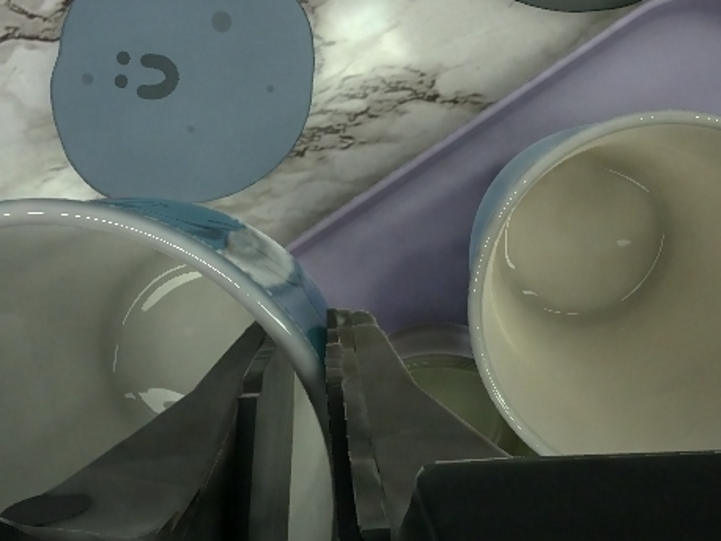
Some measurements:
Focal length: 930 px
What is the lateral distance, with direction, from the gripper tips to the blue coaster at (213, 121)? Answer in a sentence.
The side offset from the fingertips to the blue coaster at (213, 121) works out to 34 mm to the left.
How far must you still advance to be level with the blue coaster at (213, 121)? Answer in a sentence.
The axial distance from the jaws to the blue coaster at (213, 121) is 139 mm.
